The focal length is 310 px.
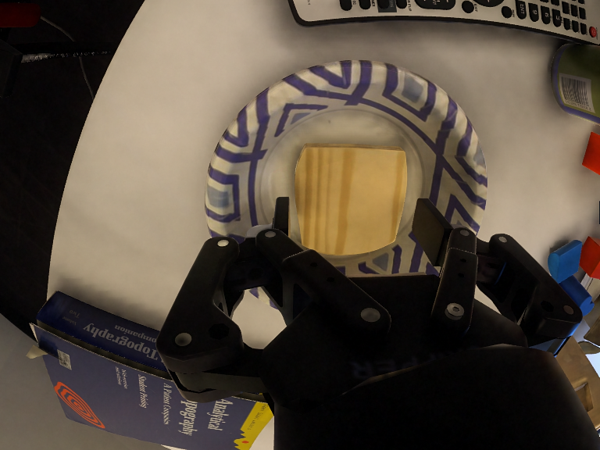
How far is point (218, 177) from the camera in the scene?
0.442 ft

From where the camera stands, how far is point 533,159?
0.168m

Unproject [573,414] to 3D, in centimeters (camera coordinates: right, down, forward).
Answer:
(4.4, 3.1, 2.8)

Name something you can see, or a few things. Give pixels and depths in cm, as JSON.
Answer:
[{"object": "small blue block", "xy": [567, 255], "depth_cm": 19.0}, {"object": "wooden block", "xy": [335, 206], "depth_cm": 17.4}]

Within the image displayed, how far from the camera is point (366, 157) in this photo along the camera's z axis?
0.159 meters

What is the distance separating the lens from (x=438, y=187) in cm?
16.3

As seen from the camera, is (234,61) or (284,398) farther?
(234,61)

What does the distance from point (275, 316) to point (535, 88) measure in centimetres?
25.3

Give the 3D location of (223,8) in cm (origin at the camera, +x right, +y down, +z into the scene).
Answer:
(-4.0, -11.3, 12.8)

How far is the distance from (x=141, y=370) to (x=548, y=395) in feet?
0.855

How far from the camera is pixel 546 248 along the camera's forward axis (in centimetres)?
20.6

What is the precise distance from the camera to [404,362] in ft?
0.227

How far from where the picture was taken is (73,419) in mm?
252

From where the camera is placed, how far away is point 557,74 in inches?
5.02

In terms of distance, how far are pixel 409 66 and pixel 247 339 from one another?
0.239m

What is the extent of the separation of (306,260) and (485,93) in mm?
151

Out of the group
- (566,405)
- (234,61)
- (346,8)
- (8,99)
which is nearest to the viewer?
(566,405)
